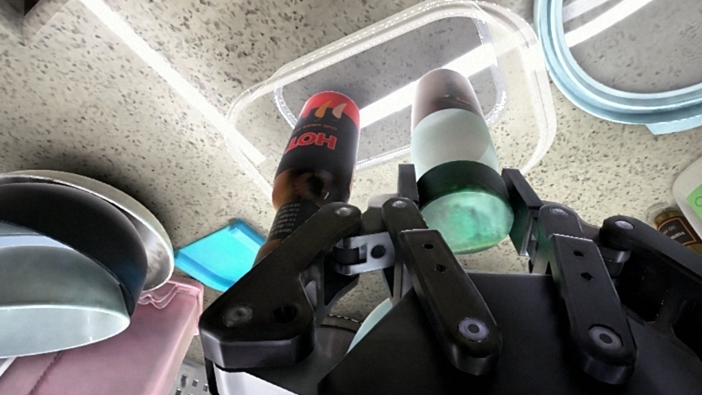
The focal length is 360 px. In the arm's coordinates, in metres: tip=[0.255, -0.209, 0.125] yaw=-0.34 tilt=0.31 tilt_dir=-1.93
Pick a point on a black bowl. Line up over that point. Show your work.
Black bowl: pixel (84, 213)
Spot straight below the gripper: (449, 144)
Offset right in the image ≈ -0.281 m
Offset up in the image ≈ -0.117 m
Image right, in the arm's axes = (cos(yaw), sin(yaw)) = (cos(-0.34), sin(-0.34)) = (0.943, -0.333)
Image up, in the arm's axes = (-sin(yaw), cos(yaw)) = (0.333, 0.943)
Move = offset right × image right + offset up × image up = -0.281 × (0.943, -0.333) + (-0.117) × (0.333, 0.943) = (-0.304, -0.017) m
New position = tip + move = (0.255, -0.209) + (-0.304, -0.017) = (-0.049, -0.226) m
Length of the move = √((-0.304)² + (-0.017)²) = 0.304 m
Lined up to begin with (within 0.02 m)? 0.304 ≥ 0.02, so no
